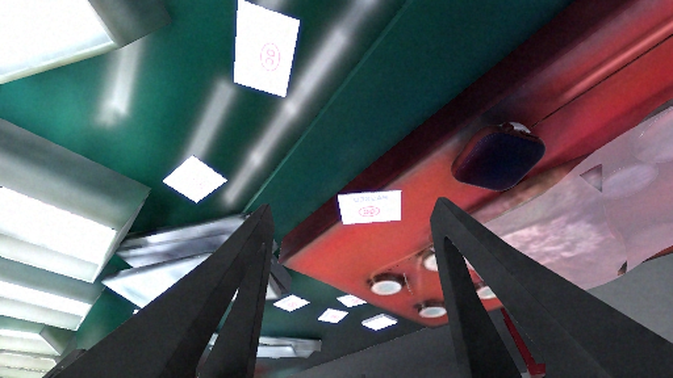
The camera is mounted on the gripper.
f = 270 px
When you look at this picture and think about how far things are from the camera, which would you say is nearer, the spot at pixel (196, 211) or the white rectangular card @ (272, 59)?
the white rectangular card @ (272, 59)
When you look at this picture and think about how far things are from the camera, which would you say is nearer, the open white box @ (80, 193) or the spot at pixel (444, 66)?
the spot at pixel (444, 66)
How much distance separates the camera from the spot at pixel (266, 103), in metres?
0.18 metres
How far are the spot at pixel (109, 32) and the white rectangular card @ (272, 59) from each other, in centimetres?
8 centimetres
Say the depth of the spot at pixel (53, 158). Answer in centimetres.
20 centimetres
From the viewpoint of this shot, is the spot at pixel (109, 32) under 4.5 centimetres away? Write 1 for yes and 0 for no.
0
